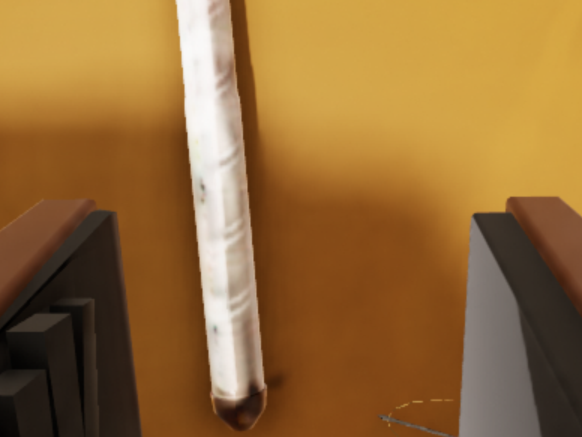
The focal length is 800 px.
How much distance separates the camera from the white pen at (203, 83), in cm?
13.8 cm.
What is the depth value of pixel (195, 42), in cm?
13.7 cm.
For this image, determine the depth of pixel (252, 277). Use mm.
146 mm.
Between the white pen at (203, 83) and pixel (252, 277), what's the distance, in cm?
3.6 cm.
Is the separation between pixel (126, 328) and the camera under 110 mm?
Yes.
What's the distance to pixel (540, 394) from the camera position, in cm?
4.1 cm.
